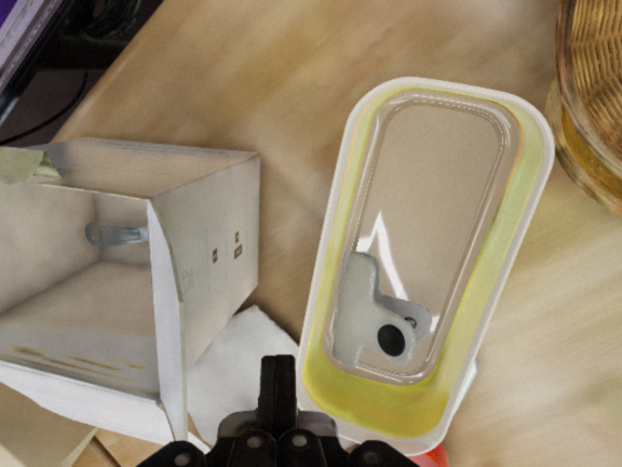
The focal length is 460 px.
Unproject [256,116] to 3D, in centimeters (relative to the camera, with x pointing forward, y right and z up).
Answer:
(34.0, -4.1, 8.7)

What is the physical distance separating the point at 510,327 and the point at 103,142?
344 millimetres

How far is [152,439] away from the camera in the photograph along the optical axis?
34.9 centimetres

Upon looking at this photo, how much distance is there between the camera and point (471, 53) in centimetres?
29.5

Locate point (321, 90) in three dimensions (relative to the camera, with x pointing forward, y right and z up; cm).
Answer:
(32.3, 0.7, 10.0)

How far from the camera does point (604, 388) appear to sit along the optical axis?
0.341m

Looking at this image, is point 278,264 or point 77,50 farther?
point 77,50

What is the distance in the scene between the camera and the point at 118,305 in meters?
0.337

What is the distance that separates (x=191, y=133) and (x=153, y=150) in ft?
0.105

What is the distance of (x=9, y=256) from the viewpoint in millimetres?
316

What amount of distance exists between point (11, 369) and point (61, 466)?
341 mm

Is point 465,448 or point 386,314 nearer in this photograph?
point 386,314

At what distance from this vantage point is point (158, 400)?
24.3cm

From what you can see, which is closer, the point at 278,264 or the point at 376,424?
the point at 376,424

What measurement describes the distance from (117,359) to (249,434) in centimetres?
17.9

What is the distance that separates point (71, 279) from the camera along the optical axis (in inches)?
14.68

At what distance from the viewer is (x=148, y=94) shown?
0.356 metres
